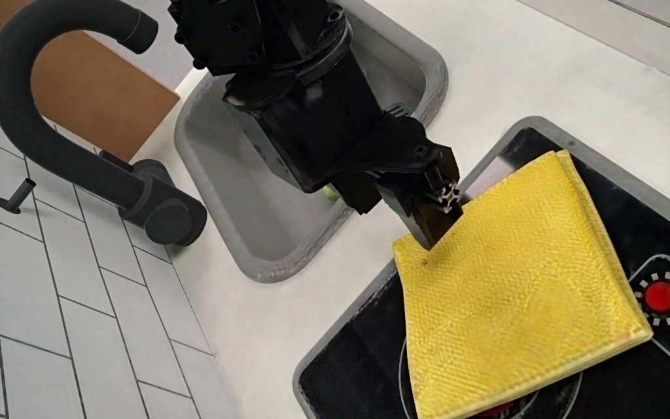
Camera-to-yellow towel located at (498, 310) range?
(A) 7.1 inches
(B) 12.3 inches
(C) 21.3 inches

B

What is the depth value of point (580, 186)?
(A) 3.2 inches
(B) 6.4 inches
(C) 12.7 inches
(D) 1.6 inches

C

Which of point (222, 192) and point (532, 241) is the camera farther from?
(A) point (532, 241)
(B) point (222, 192)

B

Please tell me the depth of point (566, 207) as seen from the camera.
(A) 8.1 inches
(B) 12.2 inches

B

How far off is point (348, 351) from whoever took this picture?
(A) 27.6 inches
(B) 7.8 inches
(C) 14.7 inches

C

Is distance camera to point (52, 243) smaller than 30 inches?
(A) No
(B) Yes

B

What depth does the camera see point (506, 338) at?
(A) 2.6 inches
(B) 1.2 inches
(C) 5.6 inches
(D) 11.9 inches

D

Quick check: how far is the yellow towel located at (498, 310) from point (222, 192)?
(A) 6.3 inches
(B) 10.6 inches
(C) 17.9 inches
(D) 3.7 inches

B

